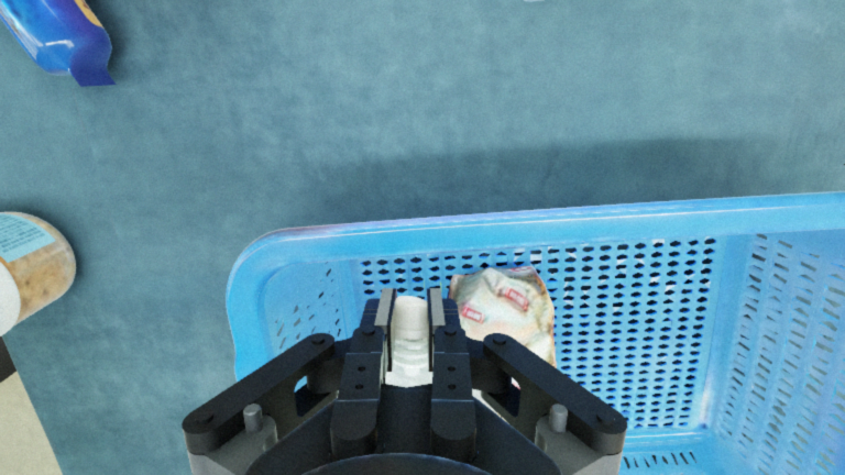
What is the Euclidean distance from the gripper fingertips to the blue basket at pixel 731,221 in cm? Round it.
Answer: I estimate 15 cm.
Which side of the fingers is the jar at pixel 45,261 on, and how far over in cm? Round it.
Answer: It comes to 24 cm left.
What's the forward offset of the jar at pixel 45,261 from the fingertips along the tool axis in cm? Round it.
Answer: Approximately 9 cm.
